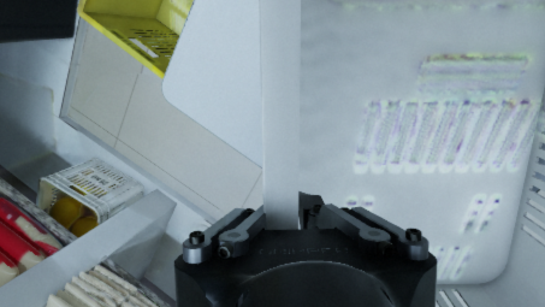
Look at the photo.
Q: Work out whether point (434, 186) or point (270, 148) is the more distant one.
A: point (434, 186)
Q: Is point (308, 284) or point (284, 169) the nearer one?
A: point (308, 284)
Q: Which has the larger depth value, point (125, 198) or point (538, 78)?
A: point (125, 198)
